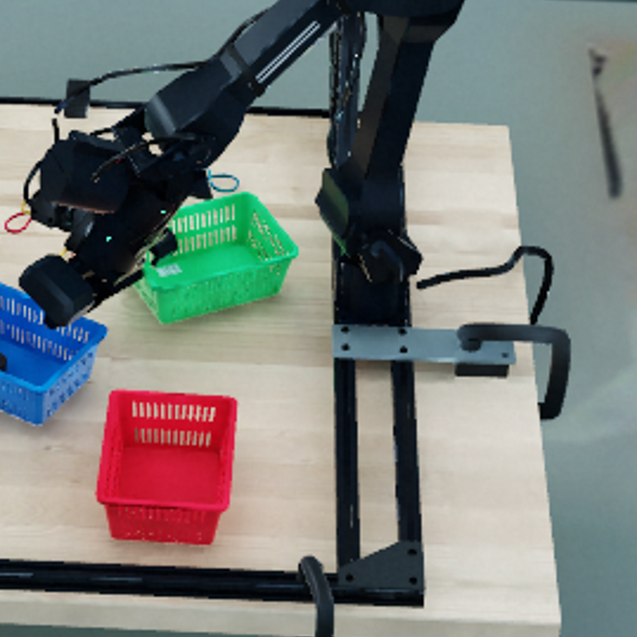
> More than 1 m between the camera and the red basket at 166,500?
yes
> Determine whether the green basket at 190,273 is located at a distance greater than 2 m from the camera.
yes
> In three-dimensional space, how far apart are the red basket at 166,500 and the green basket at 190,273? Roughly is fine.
~0.3 m
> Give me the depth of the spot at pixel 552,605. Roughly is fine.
~2.4 m
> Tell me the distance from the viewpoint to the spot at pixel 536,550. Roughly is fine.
~2.4 m
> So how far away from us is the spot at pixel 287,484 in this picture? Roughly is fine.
~2.5 m
